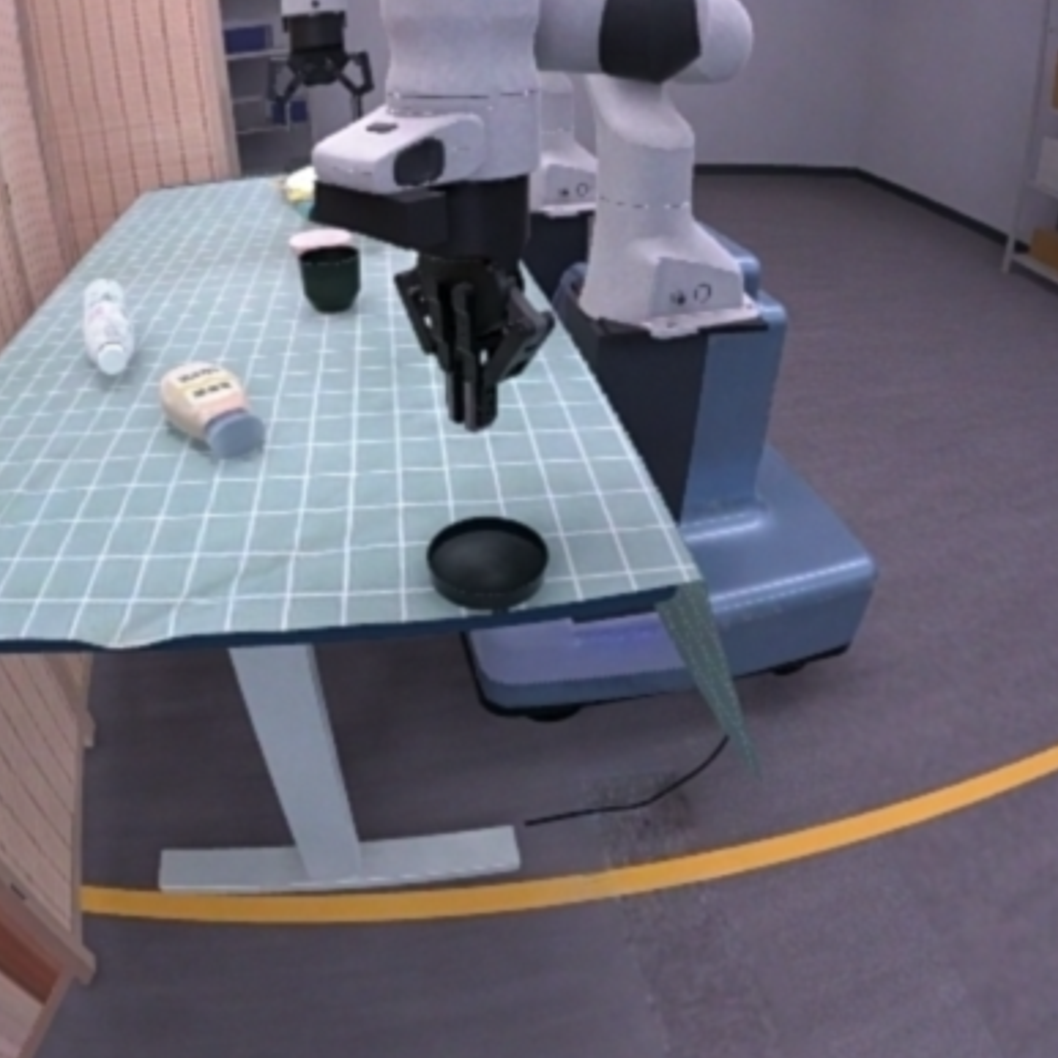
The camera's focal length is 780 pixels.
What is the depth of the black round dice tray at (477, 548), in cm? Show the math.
Physical span ≈ 8.3 cm
Edges: (427, 564), (546, 564)
Span in the image = 546 − 427 = 119 px
Depth = focal length × physical span / span in the image = 780 × 8.3 / 119 = 54.4 cm
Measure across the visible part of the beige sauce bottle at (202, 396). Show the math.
Physical span ≈ 7.5 cm
Edges: (169, 419), (234, 374)
Span in the image = √((234 − 169)² + (419 − 374)²) = 79 px
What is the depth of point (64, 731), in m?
1.125
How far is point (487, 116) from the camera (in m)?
0.382
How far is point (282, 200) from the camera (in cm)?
143.8
